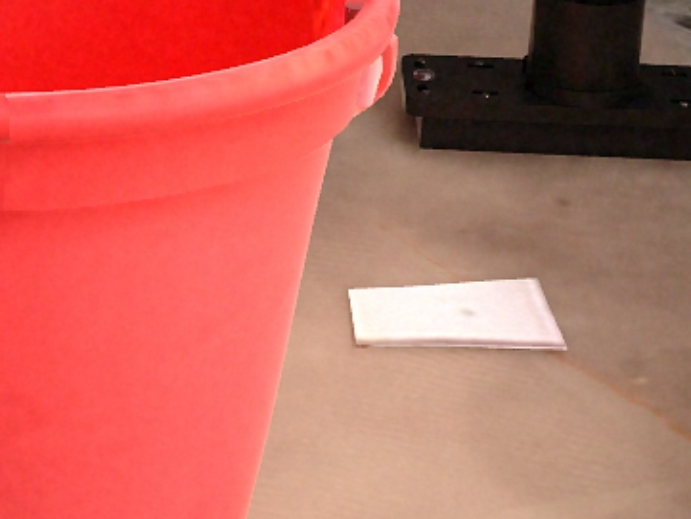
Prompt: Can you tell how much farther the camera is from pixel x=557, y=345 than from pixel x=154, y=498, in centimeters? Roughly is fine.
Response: 38 centimeters, approximately.

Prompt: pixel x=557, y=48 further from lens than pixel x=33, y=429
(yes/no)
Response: Yes

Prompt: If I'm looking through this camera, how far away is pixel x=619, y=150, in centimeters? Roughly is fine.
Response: About 164 centimeters.

